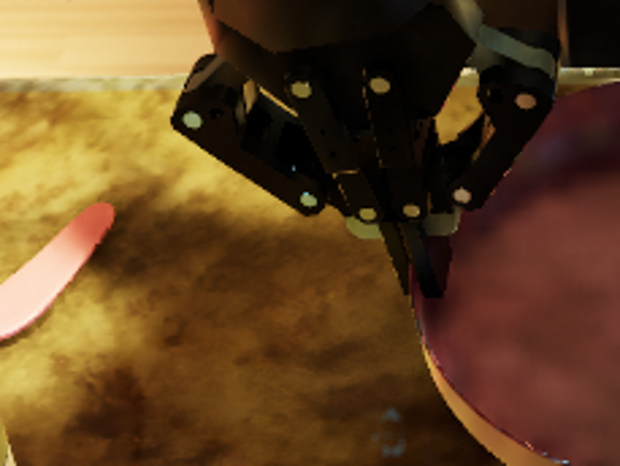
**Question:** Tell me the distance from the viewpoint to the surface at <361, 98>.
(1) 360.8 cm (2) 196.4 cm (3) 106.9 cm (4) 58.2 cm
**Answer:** (4)

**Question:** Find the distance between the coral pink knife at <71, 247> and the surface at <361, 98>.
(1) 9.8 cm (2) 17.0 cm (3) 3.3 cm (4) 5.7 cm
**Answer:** (2)

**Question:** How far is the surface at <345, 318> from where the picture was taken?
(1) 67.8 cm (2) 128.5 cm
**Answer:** (1)

